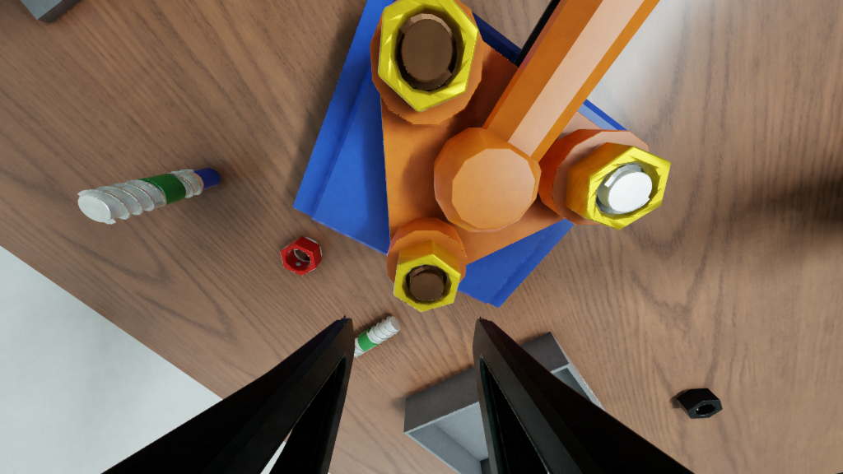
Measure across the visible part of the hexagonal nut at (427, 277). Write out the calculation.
Physical size ≈ 3.6 cm
Edge pixels: (422, 311), (434, 240)
Apparent size = √((434 − 422)² + (311 − 240)²) = 72 px
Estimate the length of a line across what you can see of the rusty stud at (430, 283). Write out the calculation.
Physical size ≈ 1.9 cm
Edge pixels: (406, 283), (445, 283)
Apparent size = 445 − 406 = 39 px
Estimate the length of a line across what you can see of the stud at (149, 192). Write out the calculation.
Physical size ≈ 2.1 cm
Edge pixels: (146, 177), (153, 209)
Apparent size = √((153 − 146)² + (209 − 177)²) = 33 px
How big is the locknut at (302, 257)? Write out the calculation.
Physical size ≈ 3.2 cm
Edge pixels: (294, 240), (309, 271)
Apparent size = √((309 − 294)² + (271 − 240)²) = 34 px
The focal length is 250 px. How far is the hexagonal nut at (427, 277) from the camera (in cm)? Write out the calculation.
Distance = focal length × physical size ÷ apparent size = 250 × 3.6 ÷ 72 = 12.5 cm
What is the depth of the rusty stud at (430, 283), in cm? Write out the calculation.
Distance = focal length × physical size ÷ apparent size = 250 × 1.9 ÷ 39 = 12.2 cm
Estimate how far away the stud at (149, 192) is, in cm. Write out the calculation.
Distance = focal length × physical size ÷ apparent size = 250 × 2.1 ÷ 33 = 15.9 cm
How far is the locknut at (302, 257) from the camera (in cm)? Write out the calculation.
Distance = focal length × physical size ÷ apparent size = 250 × 3.2 ÷ 34 = 23.5 cm
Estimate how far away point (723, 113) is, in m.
0.19
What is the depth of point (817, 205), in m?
0.22
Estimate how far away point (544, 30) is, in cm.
9.1
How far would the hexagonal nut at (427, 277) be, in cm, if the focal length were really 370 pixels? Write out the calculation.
Distance = focal length × physical size ÷ apparent size = 370 × 3.6 ÷ 72 = 18.5 cm
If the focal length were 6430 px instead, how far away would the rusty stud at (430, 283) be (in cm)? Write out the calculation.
Distance = focal length × physical size ÷ apparent size = 6430 × 1.9 ÷ 39 = 313.3 cm
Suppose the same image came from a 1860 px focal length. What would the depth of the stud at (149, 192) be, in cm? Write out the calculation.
Distance = focal length × physical size ÷ apparent size = 1860 × 2.1 ÷ 33 = 118.4 cm
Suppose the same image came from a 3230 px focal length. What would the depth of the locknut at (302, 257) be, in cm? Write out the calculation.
Distance = focal length × physical size ÷ apparent size = 3230 × 3.2 ÷ 34 = 304.0 cm
